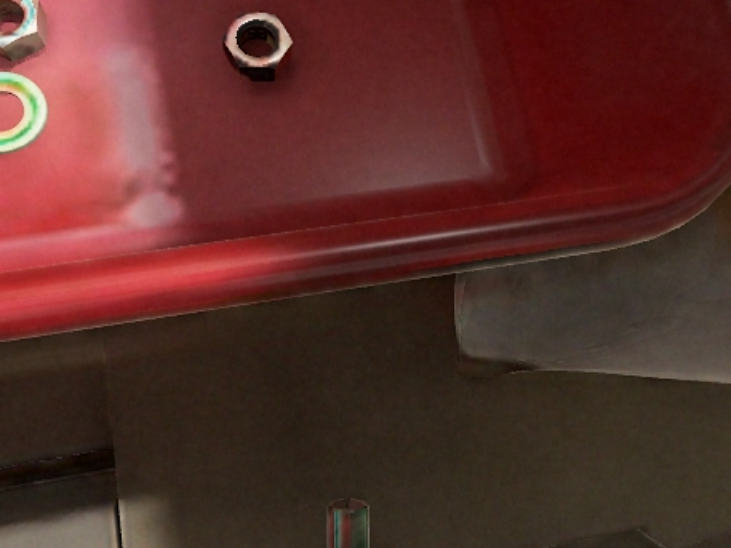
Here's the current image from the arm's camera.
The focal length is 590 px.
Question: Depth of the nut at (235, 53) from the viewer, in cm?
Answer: Roughly 11.0 cm

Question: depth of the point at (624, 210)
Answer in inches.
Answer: Roughly 3.0 in

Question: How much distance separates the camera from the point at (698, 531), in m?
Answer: Roughly 0.216 m

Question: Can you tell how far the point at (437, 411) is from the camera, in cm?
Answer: Roughly 20.9 cm

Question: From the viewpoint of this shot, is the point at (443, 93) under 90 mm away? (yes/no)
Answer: No

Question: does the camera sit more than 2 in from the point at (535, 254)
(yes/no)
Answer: Yes

